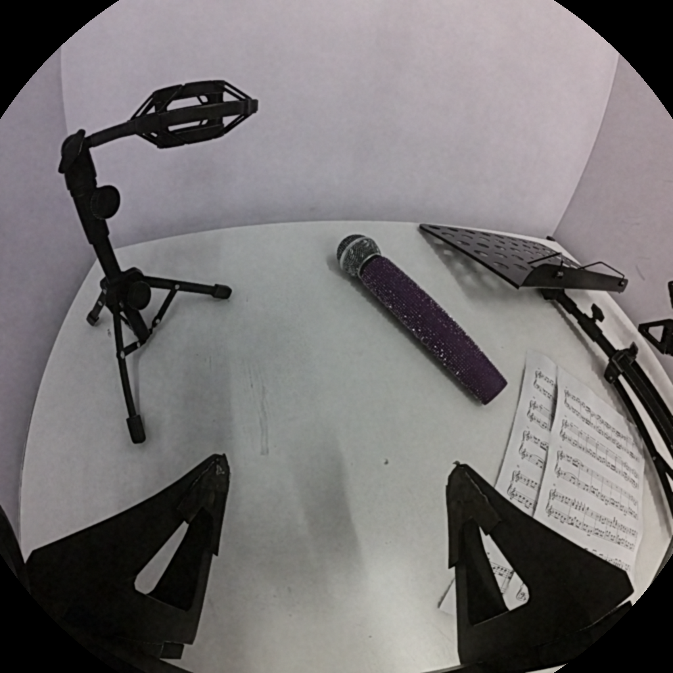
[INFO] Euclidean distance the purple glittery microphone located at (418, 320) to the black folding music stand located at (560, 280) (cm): 20.9
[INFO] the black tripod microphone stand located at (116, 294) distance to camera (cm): 15.8
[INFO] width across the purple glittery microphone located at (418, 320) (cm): 3.8
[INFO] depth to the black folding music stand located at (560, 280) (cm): 26.0
